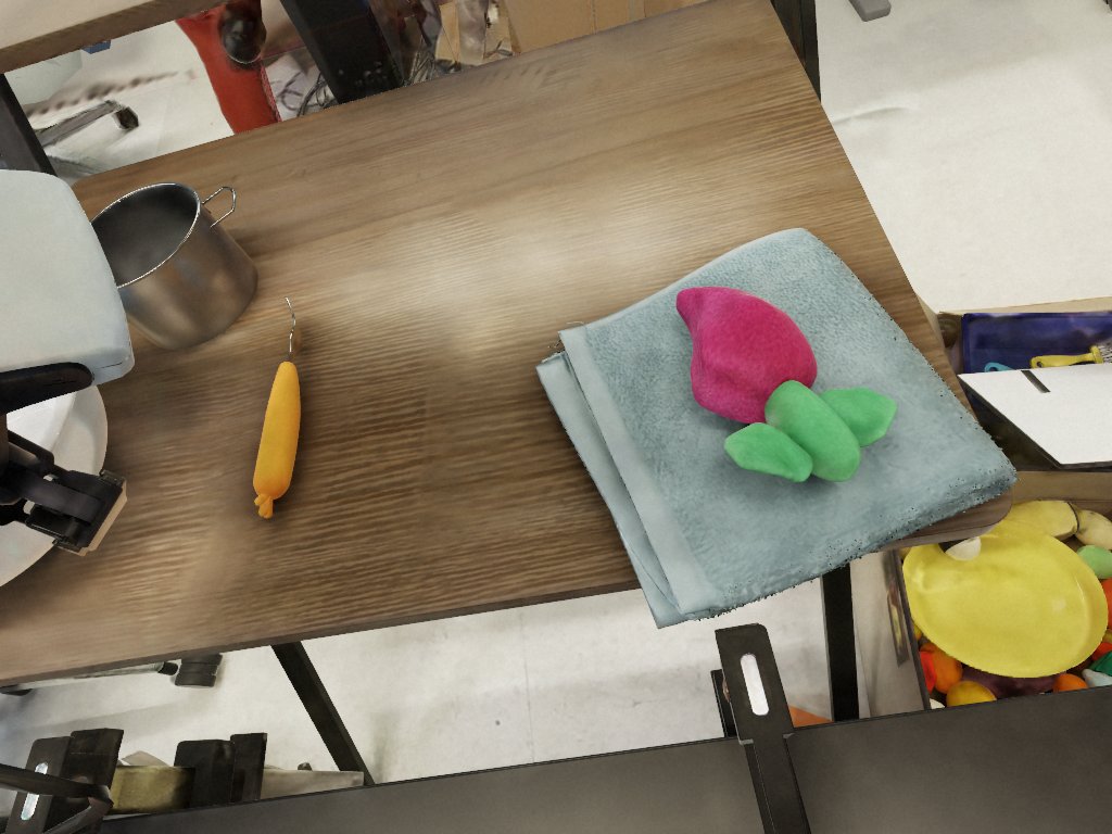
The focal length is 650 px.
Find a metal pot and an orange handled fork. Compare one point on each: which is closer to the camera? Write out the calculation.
Metal pot: at (196, 300), depth ≈ 42.3 cm
Orange handled fork: at (286, 424), depth ≈ 37.4 cm
Depths: 37.4 < 42.3
Answer: orange handled fork
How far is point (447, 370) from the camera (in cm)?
38.9
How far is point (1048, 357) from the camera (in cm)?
85.0
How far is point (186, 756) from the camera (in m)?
0.313
